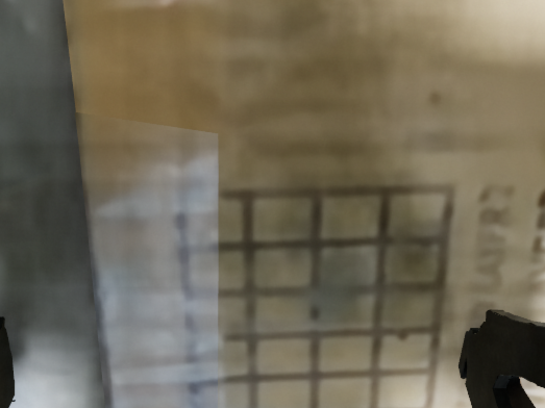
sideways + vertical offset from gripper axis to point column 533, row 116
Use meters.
right: 0.054 m; up: 0.042 m
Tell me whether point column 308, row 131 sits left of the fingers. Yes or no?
no
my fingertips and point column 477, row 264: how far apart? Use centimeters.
5.1 cm
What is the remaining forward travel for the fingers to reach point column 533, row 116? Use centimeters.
1.1 cm
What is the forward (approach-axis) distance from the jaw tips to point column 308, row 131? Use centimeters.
1.0 cm
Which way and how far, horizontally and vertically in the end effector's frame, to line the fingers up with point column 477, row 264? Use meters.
right: 0.048 m; up: 0.013 m
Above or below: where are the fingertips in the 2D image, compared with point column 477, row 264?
below
